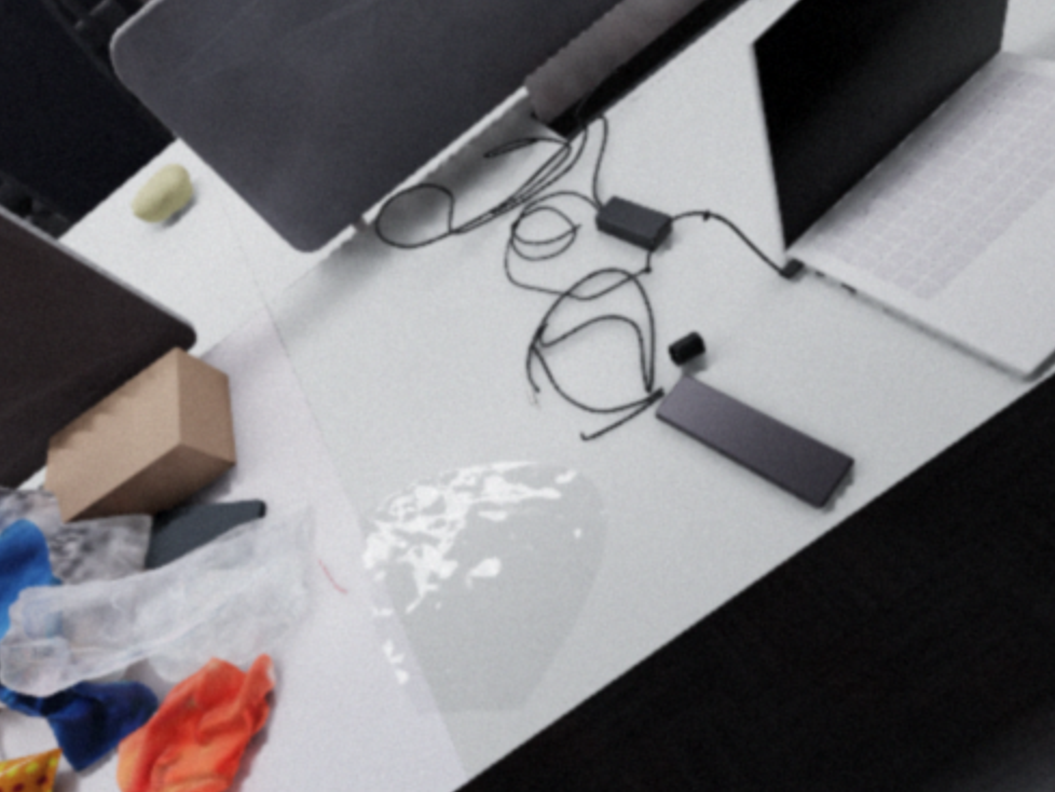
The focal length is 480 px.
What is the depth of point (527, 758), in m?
1.048
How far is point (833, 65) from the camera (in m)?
0.403
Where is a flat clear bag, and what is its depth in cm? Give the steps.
Location: (454, 570)
Endpoints: (371, 605), (597, 573)
Size in the image = √((597 − 371)² + (605 − 573)²) = 228 px
Actual size ≈ 24.2 cm
Distance from the camera = focal length × actual size ÷ size in the image = 480 × 24.2 ÷ 228 = 50.9 cm
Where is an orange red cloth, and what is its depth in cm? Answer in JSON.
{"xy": [169, 745], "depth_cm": 52.1}
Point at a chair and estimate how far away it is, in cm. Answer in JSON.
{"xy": [67, 111], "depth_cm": 133.9}
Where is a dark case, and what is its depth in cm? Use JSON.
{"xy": [195, 523], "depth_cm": 63.6}
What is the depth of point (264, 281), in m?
0.809
